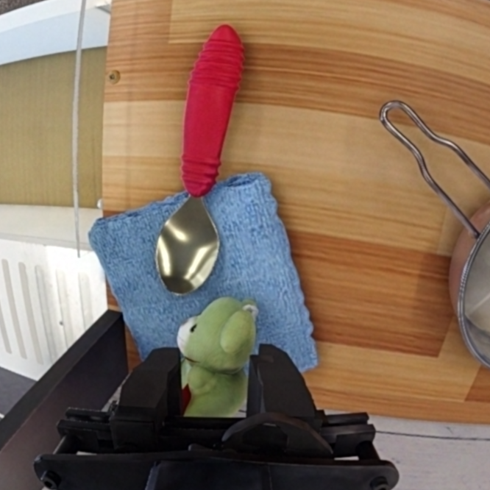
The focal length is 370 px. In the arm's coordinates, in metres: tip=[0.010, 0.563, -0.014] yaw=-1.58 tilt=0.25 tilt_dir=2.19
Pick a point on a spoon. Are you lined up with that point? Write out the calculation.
Spoon: at (221, 56)
Spot straight below the gripper: (221, 362)
Error right in the image: about -0.008 m
Error up in the image: about 0.128 m
Image right, in the arm's axes = (cos(yaw), sin(yaw)) = (cos(-1.58), sin(-1.58)) = (-0.009, -1.000)
Image up, in the arm's axes = (-sin(yaw), cos(yaw)) = (1.000, -0.009)
Move = error right * image right + error up * image up = -0.008 * (-0.009, -1.000) + 0.128 * (1.000, -0.009) = (0.128, 0.007) m
Goal = tip + move = (0.010, 0.563) + (0.128, 0.007) = (0.138, 0.570) m
Distance to move = sqrt(0.128^2 + 0.007^2) = 0.128 m
Lined up (within 0.02 m)? 0.128 >= 0.02, so no
